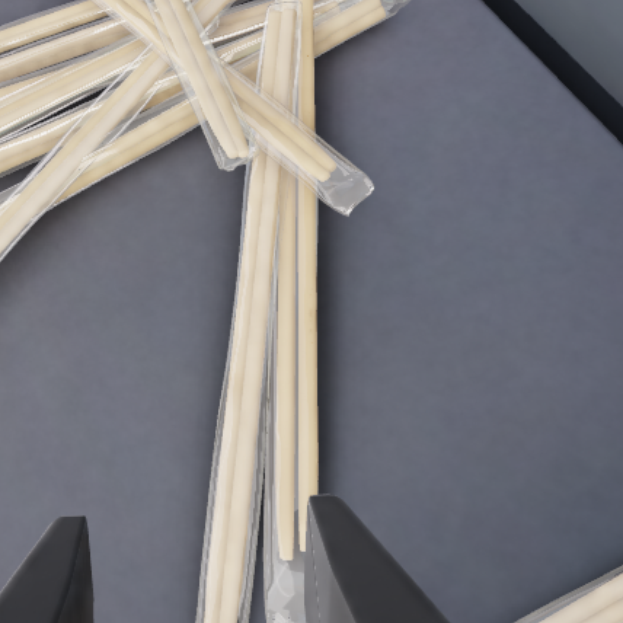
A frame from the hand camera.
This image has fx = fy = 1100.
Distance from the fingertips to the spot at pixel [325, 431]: 9in.
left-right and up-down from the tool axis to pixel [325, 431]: 2in right, 5in down.
